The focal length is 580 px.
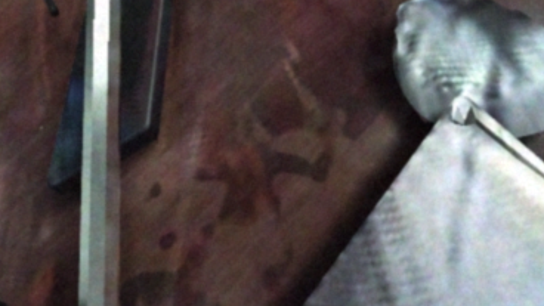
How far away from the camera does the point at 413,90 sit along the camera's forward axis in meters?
0.247

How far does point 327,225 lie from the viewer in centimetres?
24.8

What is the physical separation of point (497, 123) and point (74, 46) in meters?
0.238

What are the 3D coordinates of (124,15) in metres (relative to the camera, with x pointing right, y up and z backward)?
(-0.081, 0.076, -0.318)

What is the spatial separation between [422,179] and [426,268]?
1.34 inches

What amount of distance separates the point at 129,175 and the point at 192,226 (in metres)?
0.047

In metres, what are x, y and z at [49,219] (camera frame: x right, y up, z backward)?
(-0.110, -0.033, -0.288)

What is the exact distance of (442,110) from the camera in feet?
0.789

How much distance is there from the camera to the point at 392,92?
26.7cm

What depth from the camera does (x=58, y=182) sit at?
281mm

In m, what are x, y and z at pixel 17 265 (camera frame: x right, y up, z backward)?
(-0.123, -0.054, -0.282)

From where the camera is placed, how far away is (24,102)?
1.075ft

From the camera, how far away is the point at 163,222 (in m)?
0.270

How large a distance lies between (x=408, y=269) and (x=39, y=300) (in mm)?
170

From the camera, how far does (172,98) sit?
30.0 cm

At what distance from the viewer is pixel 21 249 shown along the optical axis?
11.23 inches
